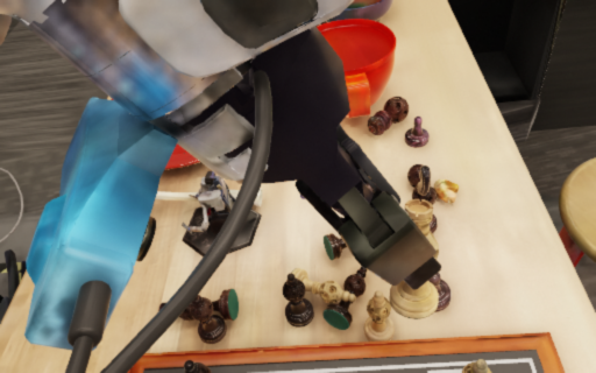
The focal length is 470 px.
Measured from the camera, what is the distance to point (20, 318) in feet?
1.661

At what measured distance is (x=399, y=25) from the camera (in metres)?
0.822

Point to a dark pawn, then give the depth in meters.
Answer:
(413, 138), 0.604 meters

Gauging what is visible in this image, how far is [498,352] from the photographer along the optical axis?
39.6 cm

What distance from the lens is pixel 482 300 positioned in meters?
0.452

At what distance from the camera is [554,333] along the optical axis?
16.59 inches

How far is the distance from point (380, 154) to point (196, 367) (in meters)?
0.357

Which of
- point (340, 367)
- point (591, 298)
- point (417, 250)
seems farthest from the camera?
point (591, 298)

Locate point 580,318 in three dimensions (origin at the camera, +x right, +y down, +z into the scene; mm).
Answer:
(255, 119, 428)

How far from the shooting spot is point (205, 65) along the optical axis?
0.149 meters

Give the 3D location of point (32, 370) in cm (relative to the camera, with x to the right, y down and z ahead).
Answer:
(-26.0, 17.9, 46.3)

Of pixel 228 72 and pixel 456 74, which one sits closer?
pixel 228 72

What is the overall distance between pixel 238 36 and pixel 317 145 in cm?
6.3

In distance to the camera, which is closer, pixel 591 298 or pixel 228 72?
pixel 228 72

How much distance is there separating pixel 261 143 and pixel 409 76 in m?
0.617

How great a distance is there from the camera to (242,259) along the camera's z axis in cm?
52.2

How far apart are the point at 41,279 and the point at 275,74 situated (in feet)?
0.337

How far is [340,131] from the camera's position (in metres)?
0.239
